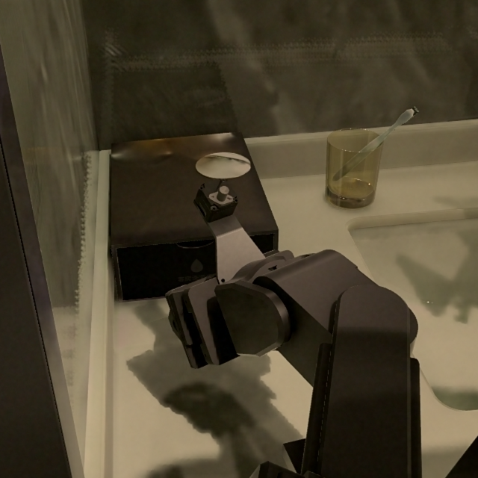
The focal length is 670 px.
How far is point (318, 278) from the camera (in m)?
0.444
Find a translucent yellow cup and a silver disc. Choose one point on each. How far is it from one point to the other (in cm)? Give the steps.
Translucent yellow cup: pixel (343, 162), depth ≈ 85.2 cm
Silver disc: pixel (228, 160), depth ≈ 85.5 cm
Difference in the image plane ≈ 14.6 cm
Depth difference = 85.5 - 85.2 = 0.3 cm
Total distance = √(difference in the image plane² + depth difference²) = √(14.6² + 0.3²) = 14.6 cm
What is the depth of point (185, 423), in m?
0.609
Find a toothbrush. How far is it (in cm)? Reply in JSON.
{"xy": [406, 116], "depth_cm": 78.9}
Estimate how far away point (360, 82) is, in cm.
92.0
